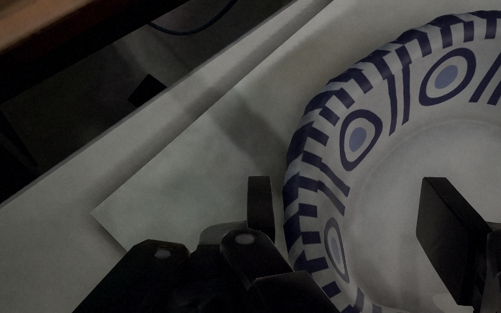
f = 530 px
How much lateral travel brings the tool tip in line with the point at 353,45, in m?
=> My estimate is 0.009 m right.
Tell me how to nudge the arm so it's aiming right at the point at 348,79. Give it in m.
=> Move the gripper 0.001 m right and 0.038 m up.
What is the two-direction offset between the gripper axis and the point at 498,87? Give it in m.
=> The sideways and vertical offset from the gripper's axis to the point at 498,87 is 0.061 m right and 0.029 m up.
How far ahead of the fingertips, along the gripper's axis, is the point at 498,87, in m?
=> 0.037 m along the approach axis.
